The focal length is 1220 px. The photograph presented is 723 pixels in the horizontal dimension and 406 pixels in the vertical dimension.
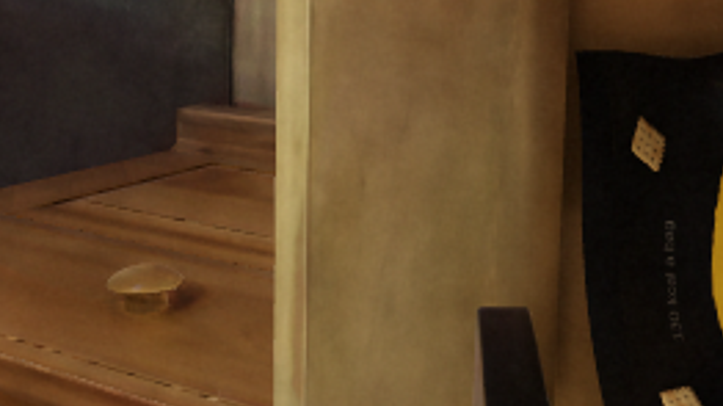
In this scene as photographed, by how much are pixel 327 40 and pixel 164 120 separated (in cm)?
111.8

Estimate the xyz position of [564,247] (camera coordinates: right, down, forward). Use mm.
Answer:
(64, 14, 383)

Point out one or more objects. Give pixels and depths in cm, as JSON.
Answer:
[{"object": "drawer", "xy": [219, 208], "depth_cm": 94.9}]

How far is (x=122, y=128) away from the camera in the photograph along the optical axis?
1416 mm

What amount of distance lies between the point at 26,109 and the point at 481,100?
1266mm

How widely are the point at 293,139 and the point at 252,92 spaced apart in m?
1.024

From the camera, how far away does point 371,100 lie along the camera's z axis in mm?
292

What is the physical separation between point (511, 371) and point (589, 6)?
234 millimetres

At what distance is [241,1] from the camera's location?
4.187ft

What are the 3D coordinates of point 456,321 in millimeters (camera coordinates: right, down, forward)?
(27, 33, 340)

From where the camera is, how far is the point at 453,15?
0.315 meters

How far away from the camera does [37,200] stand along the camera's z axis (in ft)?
3.298

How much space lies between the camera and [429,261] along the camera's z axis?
324mm

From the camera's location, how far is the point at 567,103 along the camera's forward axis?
1.223ft

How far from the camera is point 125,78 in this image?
4.584ft
